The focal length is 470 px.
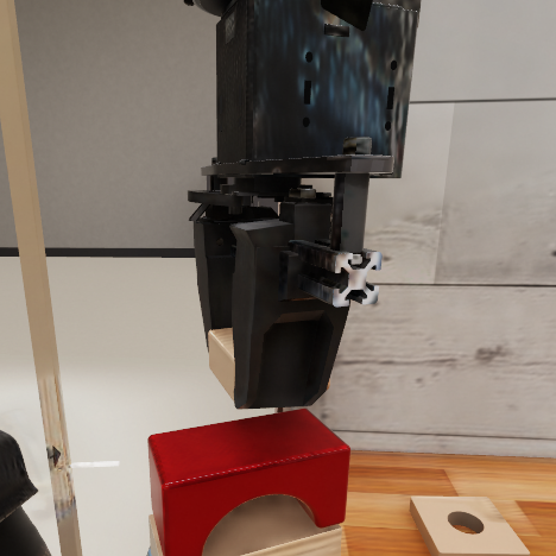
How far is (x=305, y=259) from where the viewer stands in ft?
0.33

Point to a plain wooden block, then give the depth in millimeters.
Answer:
(223, 342), 138 millimeters

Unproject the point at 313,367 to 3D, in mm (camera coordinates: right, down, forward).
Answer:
(9, 26, 129)

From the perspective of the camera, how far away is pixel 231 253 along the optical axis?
14.9 cm

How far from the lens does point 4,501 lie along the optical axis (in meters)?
0.24

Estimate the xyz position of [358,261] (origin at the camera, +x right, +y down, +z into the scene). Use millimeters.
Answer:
(15, -3, 95)

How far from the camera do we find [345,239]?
0.09m

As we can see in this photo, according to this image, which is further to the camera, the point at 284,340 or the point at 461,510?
the point at 461,510

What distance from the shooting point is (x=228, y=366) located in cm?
13.1

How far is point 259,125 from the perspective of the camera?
0.381 feet

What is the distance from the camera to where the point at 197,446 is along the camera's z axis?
14.3 centimetres

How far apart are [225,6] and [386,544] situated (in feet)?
0.82

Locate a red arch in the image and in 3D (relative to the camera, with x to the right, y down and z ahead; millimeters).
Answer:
[260,449], at (-6, 55, 142)

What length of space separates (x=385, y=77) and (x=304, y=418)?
0.11 metres

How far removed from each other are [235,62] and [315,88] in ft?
0.07

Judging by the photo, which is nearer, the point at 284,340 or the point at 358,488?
the point at 284,340

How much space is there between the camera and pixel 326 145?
0.12 metres

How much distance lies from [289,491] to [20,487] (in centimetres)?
21.8

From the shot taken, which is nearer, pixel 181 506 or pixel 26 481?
pixel 181 506
